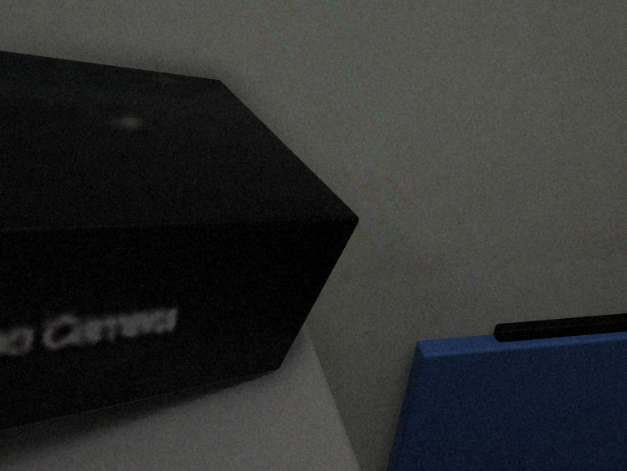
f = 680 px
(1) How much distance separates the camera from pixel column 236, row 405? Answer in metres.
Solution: 0.23 meters.
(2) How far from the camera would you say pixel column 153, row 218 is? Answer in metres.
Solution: 0.17 meters.
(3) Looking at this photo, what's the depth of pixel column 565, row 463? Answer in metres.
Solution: 0.47 meters.
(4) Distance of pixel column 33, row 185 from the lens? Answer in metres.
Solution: 0.16 meters.
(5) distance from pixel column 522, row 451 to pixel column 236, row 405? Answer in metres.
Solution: 0.28 meters.
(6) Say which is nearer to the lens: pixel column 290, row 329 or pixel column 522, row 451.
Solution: Pixel column 290, row 329.
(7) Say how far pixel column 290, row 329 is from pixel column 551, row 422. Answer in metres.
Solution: 0.27 meters.
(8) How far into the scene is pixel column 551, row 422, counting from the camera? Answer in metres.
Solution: 0.44 meters.
